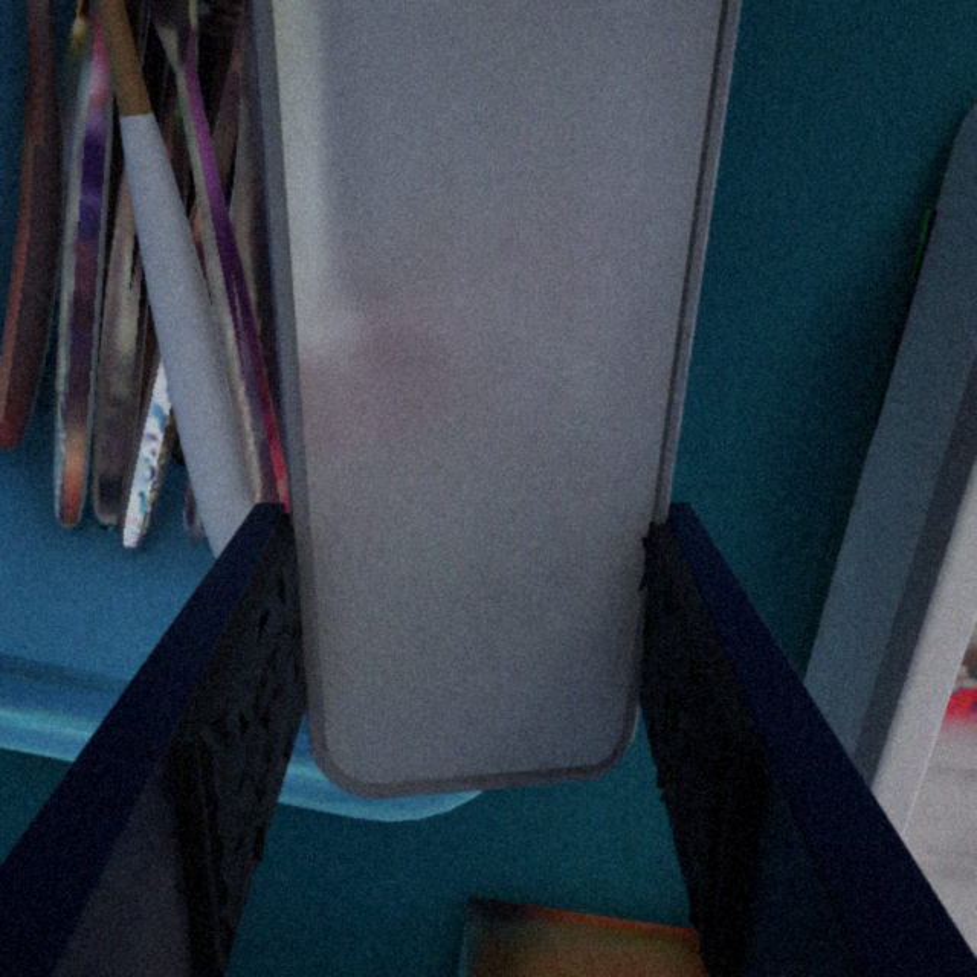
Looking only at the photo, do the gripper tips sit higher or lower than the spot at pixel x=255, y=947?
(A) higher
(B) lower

A

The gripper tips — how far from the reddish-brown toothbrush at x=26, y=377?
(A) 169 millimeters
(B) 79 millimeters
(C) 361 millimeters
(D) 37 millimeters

A

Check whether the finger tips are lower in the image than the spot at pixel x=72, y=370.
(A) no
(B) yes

B

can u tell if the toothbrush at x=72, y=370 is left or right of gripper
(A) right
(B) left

B

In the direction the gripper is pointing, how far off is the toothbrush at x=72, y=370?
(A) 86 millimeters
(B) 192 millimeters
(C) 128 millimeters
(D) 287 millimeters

C

